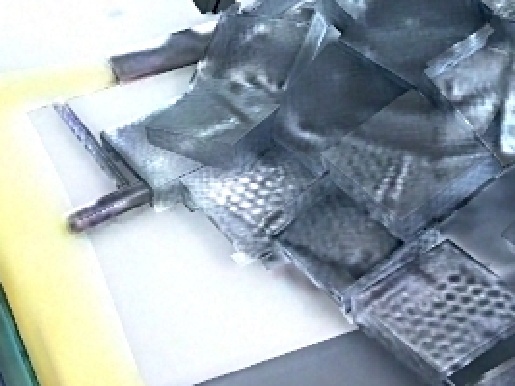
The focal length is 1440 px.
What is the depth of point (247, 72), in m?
0.579
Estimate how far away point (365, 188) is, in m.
0.483
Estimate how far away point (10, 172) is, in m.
0.565
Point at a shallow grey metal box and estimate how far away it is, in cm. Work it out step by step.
Location: (415, 321)
Opposite edges: (388, 353), (501, 278)
Span in pixels = √((501 − 388)² + (353 − 278)²) = 136 px
True span ≈ 4.4 cm
Depth = focal length × true span / span in pixels = 1440 × 4.4 / 136 = 46.6 cm
